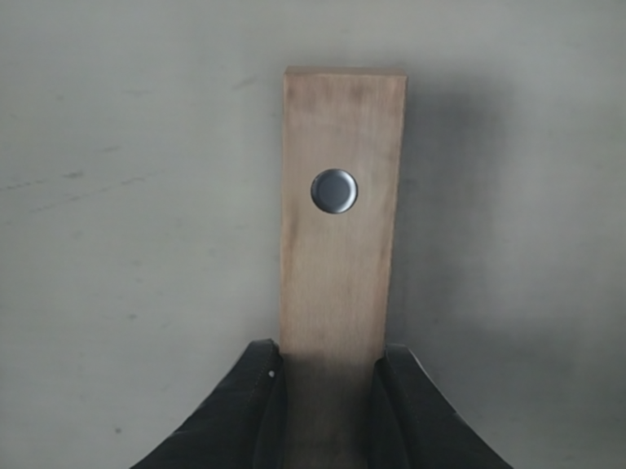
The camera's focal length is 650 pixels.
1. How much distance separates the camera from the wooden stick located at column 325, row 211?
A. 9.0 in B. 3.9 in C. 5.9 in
B.
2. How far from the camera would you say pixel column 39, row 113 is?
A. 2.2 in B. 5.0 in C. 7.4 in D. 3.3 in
B.
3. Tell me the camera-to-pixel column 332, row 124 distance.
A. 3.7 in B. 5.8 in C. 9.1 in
A.
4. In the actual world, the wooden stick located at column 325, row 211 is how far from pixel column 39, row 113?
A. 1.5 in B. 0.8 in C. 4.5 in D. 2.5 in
D.
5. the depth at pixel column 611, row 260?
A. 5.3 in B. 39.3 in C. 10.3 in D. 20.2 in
A.
